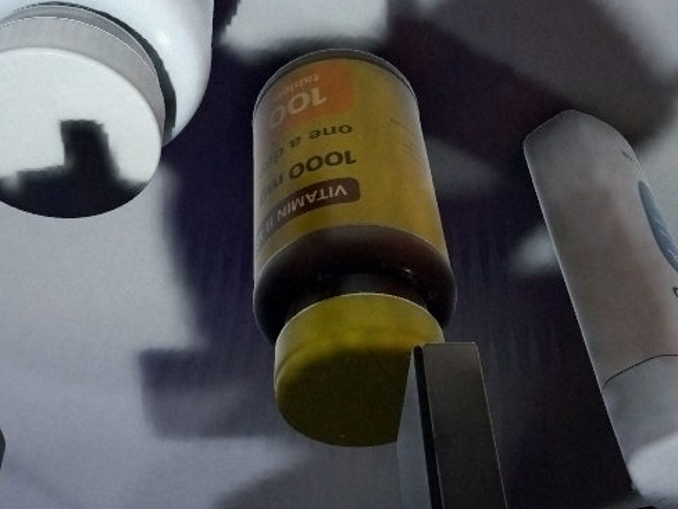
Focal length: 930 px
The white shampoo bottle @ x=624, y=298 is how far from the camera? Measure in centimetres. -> 23.9
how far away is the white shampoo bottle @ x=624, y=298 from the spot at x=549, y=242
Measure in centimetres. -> 9.6
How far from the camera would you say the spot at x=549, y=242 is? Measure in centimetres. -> 33.4
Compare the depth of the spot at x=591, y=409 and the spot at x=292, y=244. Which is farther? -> spot at x=591, y=409
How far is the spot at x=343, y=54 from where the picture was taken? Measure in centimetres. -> 26.4
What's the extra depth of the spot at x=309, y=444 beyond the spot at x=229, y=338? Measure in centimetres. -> 5.5
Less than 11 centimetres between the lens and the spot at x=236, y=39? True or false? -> False
